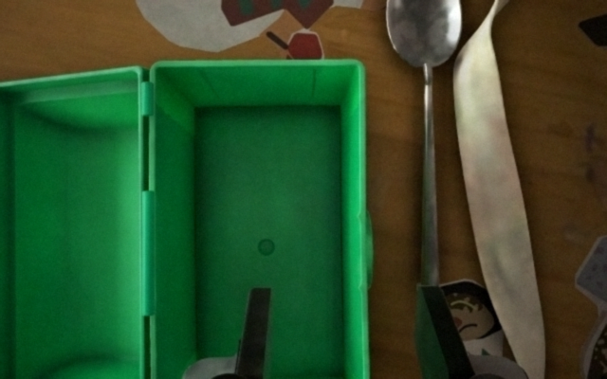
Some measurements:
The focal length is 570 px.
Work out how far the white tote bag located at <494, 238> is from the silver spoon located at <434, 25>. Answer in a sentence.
They're about 10.2 centimeters apart.
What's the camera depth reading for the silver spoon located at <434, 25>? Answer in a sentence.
The camera is 26.2 centimeters from the silver spoon located at <434, 25>.
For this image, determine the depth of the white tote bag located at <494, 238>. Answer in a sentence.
It's about 25.6 centimeters away.
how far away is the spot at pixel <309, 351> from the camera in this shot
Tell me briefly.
Around 25.6 centimeters.
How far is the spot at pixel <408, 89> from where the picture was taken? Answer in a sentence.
Its depth is about 26.4 centimeters.
